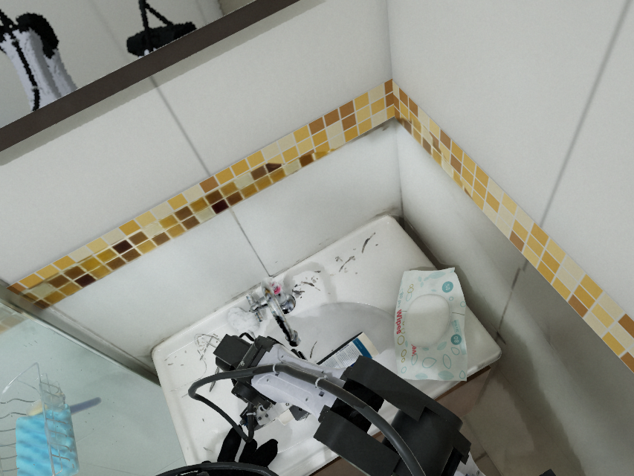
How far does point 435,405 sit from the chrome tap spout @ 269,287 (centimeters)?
Around 33.8 cm.
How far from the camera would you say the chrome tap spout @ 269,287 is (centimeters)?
Around 72.8 cm.
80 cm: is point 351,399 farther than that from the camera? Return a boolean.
False
